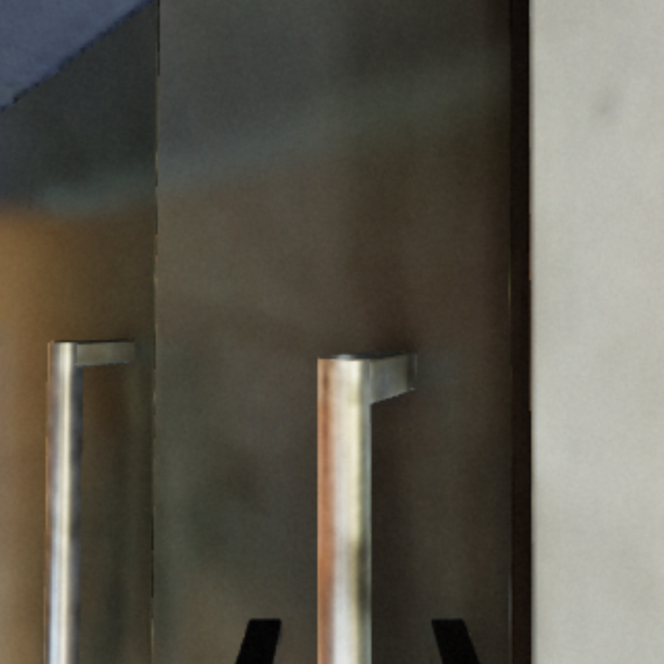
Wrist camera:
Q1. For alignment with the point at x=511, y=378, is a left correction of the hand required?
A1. no

